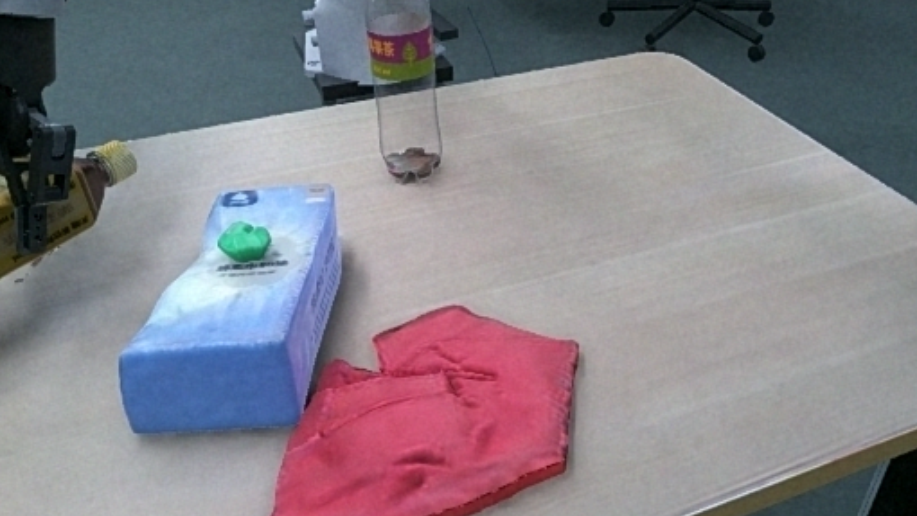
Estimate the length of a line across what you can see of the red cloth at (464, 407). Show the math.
Real size ≈ 22.4 cm
Opposite edges: (277, 481), (577, 363)
Apparent size = √((577 - 277)² + (481 - 363)²) = 322 px
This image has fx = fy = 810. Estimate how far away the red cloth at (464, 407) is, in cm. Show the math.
Distance from the camera = focal length × real size / apparent size = 810 × 22.4 / 322 = 56.3 cm
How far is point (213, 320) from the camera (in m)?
0.536
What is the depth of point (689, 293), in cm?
69.0
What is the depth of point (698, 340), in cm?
64.1
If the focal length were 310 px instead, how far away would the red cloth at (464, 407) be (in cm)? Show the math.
Distance from the camera = focal length × real size / apparent size = 310 × 22.4 / 322 = 21.6 cm
